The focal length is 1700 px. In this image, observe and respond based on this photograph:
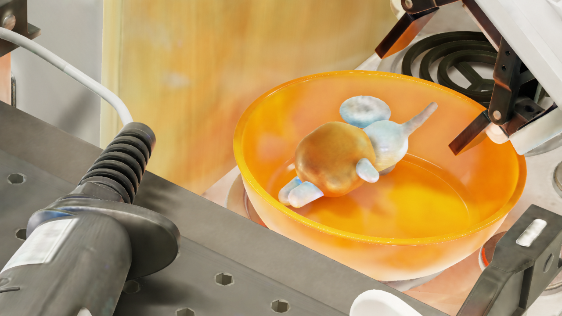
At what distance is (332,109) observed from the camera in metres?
0.987

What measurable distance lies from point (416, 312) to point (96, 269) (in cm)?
18.4

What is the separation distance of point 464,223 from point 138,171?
32.3 cm

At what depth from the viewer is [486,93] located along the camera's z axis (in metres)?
1.057

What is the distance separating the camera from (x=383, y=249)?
863 millimetres

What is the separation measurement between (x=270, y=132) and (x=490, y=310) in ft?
1.257

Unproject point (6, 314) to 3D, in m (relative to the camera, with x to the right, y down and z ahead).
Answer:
(-0.087, 0.050, 0.537)

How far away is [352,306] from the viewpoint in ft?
1.409

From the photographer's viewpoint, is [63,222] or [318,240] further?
[318,240]

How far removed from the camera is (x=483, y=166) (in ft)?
3.154

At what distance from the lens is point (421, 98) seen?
38.74 inches

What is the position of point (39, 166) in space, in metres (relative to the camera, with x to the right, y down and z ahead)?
(-0.100, 0.004, 0.705)

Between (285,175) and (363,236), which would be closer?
(363,236)

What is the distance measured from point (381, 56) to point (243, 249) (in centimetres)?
24.8

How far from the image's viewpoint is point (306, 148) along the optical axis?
0.929 metres

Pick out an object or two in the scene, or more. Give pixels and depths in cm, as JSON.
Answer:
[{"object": "toy", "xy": [331, 160], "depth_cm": 92.2}]

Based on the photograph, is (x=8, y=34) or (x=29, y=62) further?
(x=29, y=62)

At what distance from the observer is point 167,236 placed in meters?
0.608
